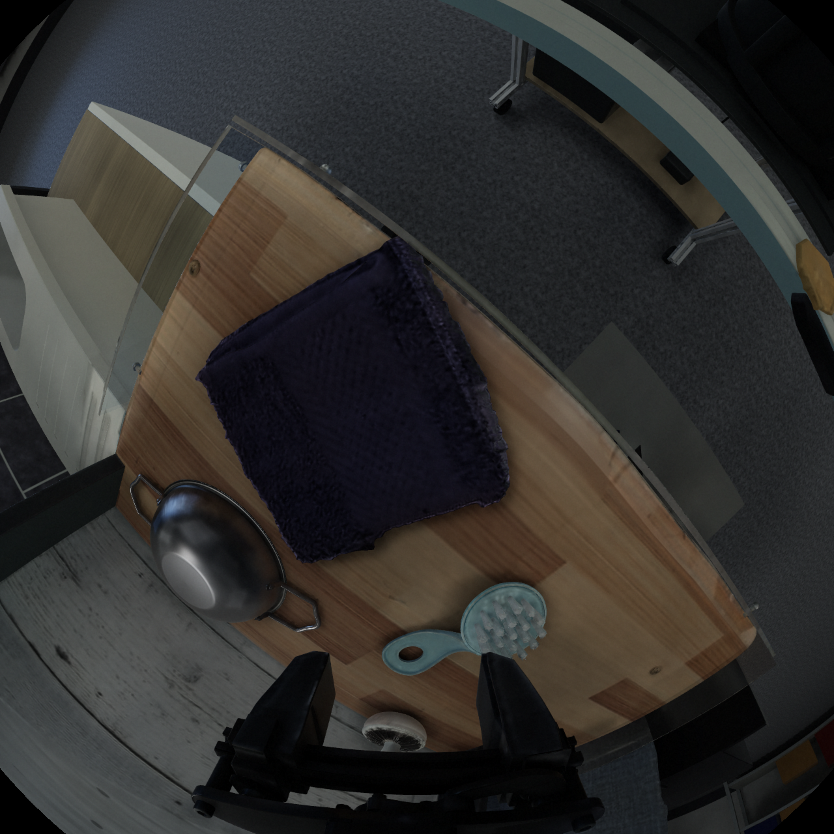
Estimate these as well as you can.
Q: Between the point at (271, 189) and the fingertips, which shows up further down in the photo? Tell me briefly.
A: In the photo, the fingertips appear further down.
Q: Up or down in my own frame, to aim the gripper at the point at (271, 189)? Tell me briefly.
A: You'd move up.
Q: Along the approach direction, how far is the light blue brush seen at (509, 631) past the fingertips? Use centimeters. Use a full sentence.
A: Along the tool axis, the light blue brush seen at (509, 631) sits beyond the tool tip by 2.9 cm.
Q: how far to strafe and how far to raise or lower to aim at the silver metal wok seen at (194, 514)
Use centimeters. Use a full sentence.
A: Aligning the claw with the silver metal wok seen at (194, 514) in the gripper's frame takes 10.7 cm left and 4.1 cm up.
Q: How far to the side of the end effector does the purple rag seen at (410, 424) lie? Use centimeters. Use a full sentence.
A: To line the gripper up with the purple rag seen at (410, 424), it needs to move 0.3 cm right.
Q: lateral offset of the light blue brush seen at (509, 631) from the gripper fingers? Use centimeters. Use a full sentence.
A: The side-to-side move that centers the gripper on the light blue brush seen at (509, 631) is 4.5 cm right.
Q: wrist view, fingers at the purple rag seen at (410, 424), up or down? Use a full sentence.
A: In the wrist camera frame, the gripper points at the purple rag seen at (410, 424) by going up.
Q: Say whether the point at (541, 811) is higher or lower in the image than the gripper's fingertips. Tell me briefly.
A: In the image, the point at (541, 811) appears lower than the gripper's fingertips.
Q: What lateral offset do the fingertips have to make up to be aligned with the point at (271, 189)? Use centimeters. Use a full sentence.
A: The arm's lateral step to align the jaws with the point at (271, 189) is 5.5 cm left.
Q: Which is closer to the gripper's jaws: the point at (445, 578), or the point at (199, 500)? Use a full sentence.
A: Checking the point at (445, 578) against the point at (199, 500), the one nearer my gripper is the point at (445, 578).
